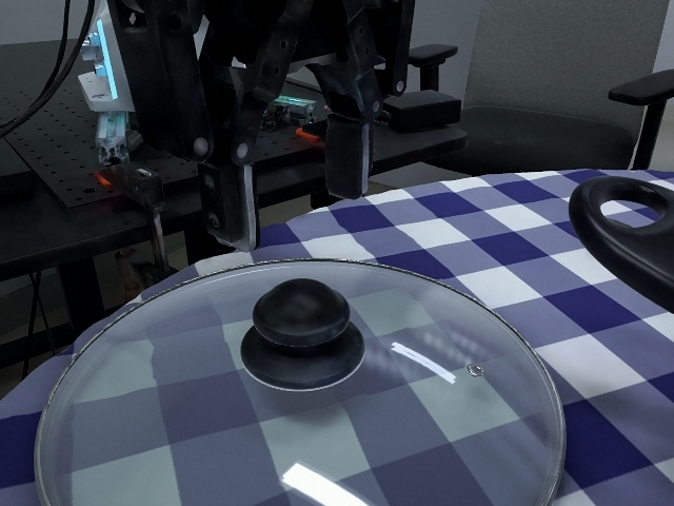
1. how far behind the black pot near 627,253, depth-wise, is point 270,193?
Depth-wise, point 270,193 exceeds the black pot near 627,253 by 0.319 m.
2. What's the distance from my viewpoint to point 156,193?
Measured from the camera, point 156,193 is 0.436 m away.
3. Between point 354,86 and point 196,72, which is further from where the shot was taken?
Between point 196,72 and point 354,86, the more distant from the lens is point 354,86.
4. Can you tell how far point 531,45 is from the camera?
Point 531,45 is at a depth of 1.533 m.
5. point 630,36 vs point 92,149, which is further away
Given point 630,36 and point 92,149, the farther one from the lens is point 630,36.
